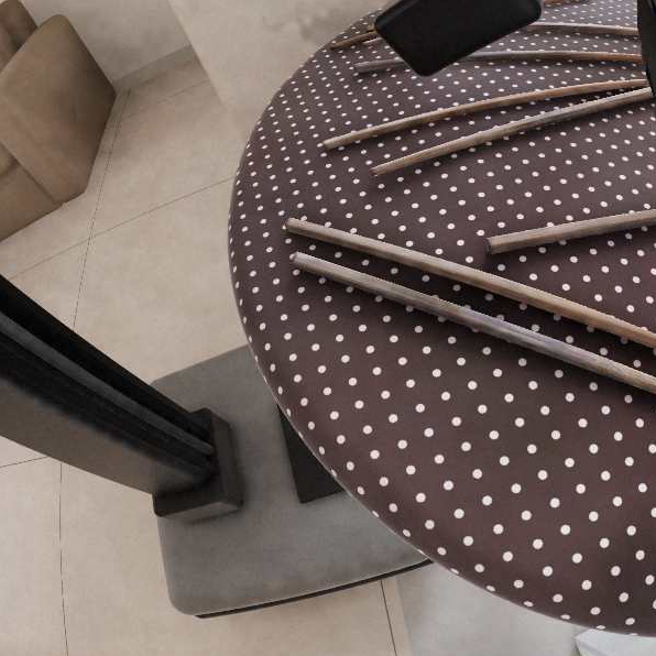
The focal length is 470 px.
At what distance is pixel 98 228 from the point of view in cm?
155.5

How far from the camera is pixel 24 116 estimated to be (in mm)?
1332

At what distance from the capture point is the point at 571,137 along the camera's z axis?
246mm

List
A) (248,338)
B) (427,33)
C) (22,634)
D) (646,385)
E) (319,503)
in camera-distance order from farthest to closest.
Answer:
1. (22,634)
2. (319,503)
3. (248,338)
4. (646,385)
5. (427,33)

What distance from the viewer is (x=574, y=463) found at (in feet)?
0.539

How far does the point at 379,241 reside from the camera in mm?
237

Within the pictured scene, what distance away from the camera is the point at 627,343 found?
0.591 ft

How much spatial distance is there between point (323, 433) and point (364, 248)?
3.79 inches

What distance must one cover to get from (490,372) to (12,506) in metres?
1.414

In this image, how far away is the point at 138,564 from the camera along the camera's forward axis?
918mm

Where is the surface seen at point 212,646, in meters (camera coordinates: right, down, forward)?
(-0.237, 0.650, 0.791)

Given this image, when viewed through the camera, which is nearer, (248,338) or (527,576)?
(527,576)

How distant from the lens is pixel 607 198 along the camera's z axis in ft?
0.718

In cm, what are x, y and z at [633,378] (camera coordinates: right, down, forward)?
(12.8, 2.1, 16.8)

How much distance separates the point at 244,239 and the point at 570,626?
84.6 centimetres

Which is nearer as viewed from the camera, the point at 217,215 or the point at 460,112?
the point at 460,112

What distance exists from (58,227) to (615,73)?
1913 mm
